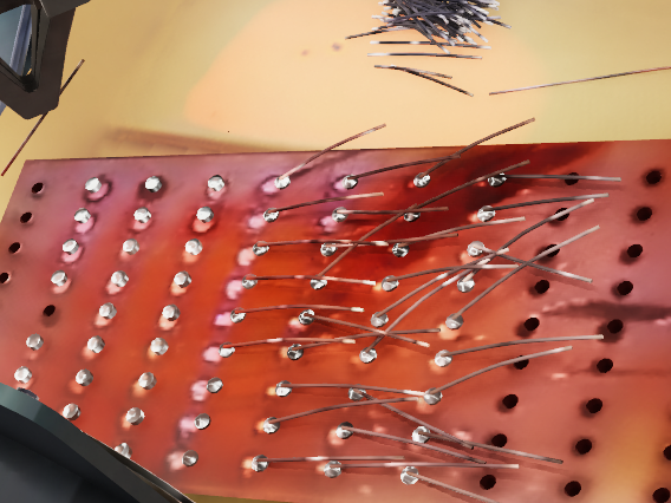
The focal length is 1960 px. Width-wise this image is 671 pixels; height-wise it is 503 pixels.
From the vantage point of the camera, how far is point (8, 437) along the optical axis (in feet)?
1.827

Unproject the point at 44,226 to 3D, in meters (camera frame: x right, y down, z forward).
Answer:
(-0.119, -0.010, 0.799)

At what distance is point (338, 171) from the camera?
29.36 inches

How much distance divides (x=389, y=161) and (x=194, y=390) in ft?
0.372

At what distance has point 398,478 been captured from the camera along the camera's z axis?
0.655 meters

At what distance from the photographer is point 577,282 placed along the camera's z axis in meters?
0.669

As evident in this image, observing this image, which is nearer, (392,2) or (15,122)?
(392,2)

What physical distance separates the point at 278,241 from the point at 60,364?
0.097 meters

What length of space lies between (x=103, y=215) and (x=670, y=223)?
239 millimetres

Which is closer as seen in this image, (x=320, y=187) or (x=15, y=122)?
(x=320, y=187)

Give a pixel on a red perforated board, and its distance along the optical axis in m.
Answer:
(603, 308), 0.659 m

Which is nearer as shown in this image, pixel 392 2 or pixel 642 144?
pixel 642 144

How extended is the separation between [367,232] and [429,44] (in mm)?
127

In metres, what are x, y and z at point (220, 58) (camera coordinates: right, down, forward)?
(-0.051, -0.086, 0.870)

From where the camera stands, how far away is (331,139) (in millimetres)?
813

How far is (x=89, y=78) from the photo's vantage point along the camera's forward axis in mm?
900

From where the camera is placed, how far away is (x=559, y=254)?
0.679 m

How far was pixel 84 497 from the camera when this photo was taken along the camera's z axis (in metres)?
0.564
